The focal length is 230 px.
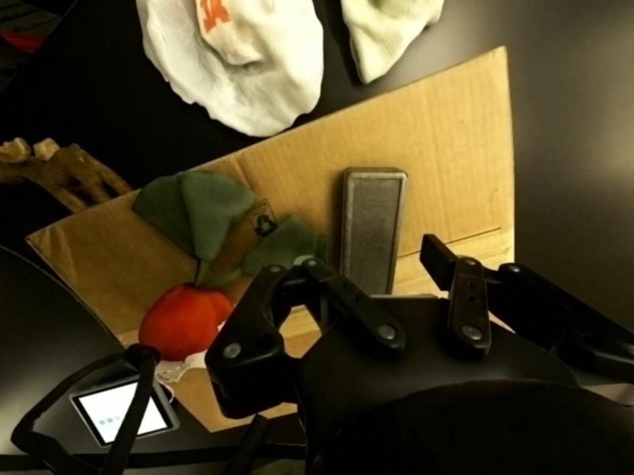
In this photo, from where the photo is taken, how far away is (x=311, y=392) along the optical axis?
2.50 inches

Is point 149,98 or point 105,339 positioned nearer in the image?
point 149,98

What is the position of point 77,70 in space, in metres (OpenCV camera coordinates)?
(-0.398, -0.281, 0.421)

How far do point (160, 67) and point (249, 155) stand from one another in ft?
1.023

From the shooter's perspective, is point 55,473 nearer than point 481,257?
Yes

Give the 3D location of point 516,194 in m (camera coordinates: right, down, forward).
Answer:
(0.425, -0.090, 0.466)

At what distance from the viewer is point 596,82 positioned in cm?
38.2

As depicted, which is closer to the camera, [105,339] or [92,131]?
[92,131]

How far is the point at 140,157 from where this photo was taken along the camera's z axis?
0.474 metres

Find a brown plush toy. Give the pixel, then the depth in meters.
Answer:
(85, 174), 0.442 meters

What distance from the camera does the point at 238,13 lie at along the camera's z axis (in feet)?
1.039

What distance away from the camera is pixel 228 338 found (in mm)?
80

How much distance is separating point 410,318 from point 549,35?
57.5 cm

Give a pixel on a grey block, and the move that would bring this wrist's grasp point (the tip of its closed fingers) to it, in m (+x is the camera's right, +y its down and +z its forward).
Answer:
[366, 229], offset (0.002, -0.011, 0.029)

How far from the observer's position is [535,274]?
0.340 ft

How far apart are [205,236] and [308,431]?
0.182 m

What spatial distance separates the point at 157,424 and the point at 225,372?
912 millimetres

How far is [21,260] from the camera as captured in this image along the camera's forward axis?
0.581m

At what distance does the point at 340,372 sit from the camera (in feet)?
0.223
